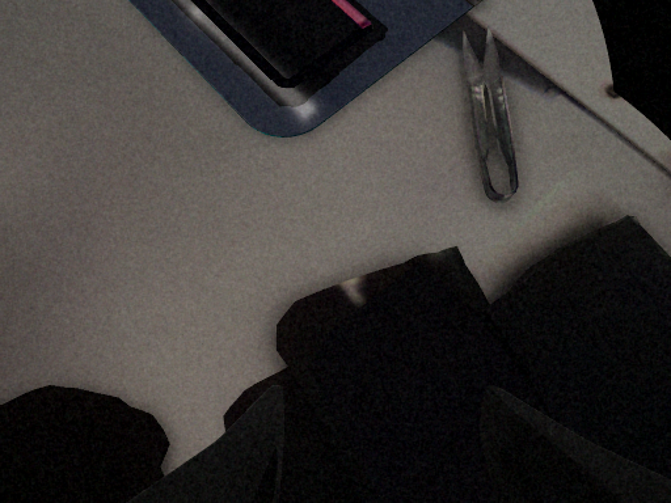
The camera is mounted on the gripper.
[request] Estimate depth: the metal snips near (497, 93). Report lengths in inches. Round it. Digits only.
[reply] 10
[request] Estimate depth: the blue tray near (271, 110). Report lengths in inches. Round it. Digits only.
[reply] 10
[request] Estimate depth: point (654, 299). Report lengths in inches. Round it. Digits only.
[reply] 9
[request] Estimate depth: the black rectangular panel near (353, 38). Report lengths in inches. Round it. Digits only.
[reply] 11
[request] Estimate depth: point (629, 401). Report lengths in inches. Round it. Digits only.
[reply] 8
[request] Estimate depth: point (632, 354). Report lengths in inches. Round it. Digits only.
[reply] 9
